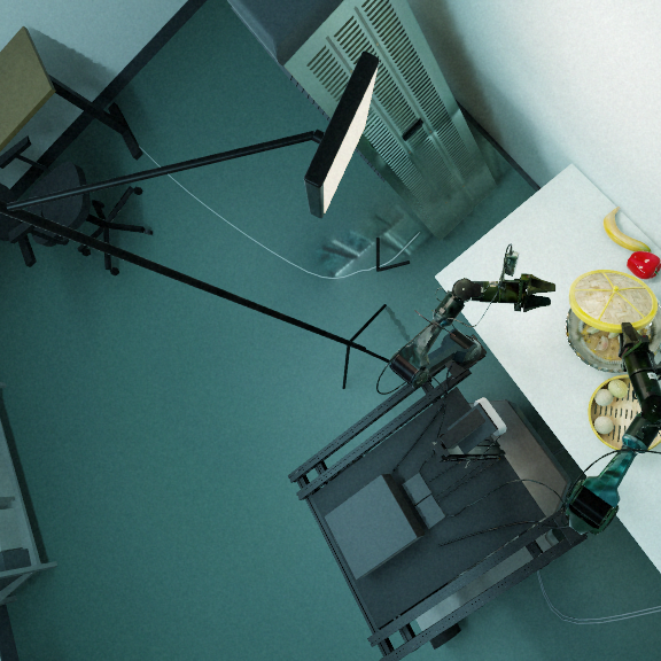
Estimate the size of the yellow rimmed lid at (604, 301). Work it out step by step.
Real span ≈ 22.3 cm
Opposite edges: (569, 301), (657, 301)
Apparent span = 657 − 569 = 88 px
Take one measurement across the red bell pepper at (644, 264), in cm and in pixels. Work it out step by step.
Real span ≈ 9.4 cm
Opposite edges: (629, 257), (658, 271)
Apparent span = √((658 − 629)² + (271 − 257)²) = 32 px
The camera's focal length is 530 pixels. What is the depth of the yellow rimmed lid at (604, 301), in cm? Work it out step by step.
Depth = focal length × real span ÷ apparent span = 530 × 22.3 ÷ 88 = 134.3 cm
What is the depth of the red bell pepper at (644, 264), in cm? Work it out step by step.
Depth = focal length × real span ÷ apparent span = 530 × 9.4 ÷ 32 = 155.7 cm
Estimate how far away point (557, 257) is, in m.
1.731
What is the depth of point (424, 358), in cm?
138.5
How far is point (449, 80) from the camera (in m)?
2.595
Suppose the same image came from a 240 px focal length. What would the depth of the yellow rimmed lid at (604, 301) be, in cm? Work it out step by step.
Depth = focal length × real span ÷ apparent span = 240 × 22.3 ÷ 88 = 60.8 cm
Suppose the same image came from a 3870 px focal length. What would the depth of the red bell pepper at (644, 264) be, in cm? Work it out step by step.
Depth = focal length × real span ÷ apparent span = 3870 × 9.4 ÷ 32 = 1136.8 cm
